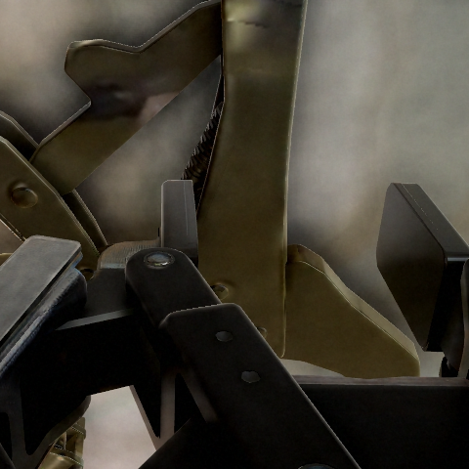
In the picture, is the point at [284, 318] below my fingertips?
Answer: yes
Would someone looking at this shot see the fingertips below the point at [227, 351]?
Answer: no
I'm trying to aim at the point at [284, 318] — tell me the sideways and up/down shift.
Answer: 1 cm right, 4 cm down
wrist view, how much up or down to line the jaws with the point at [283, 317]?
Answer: 4 cm down
